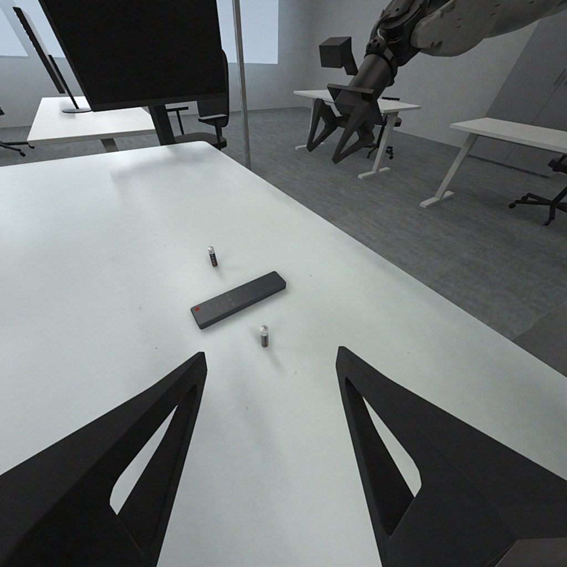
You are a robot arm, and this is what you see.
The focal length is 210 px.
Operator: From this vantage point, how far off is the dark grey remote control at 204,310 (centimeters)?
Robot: About 31.5 cm.
